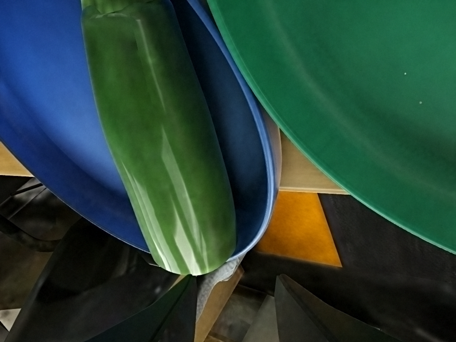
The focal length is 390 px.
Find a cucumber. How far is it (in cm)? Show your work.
Pixel: (187, 225)
Endpoints: (108, 148), (210, 114)
Size in pixels = √((210 − 108)² + (148 − 114)²) = 108 px
Physical size ≈ 3.7 cm
Depth = focal length × physical size ÷ size in pixels = 390 × 3.7 ÷ 108 = 13.4 cm
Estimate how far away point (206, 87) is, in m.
0.15
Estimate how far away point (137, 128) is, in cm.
12.3
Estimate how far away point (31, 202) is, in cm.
108.1
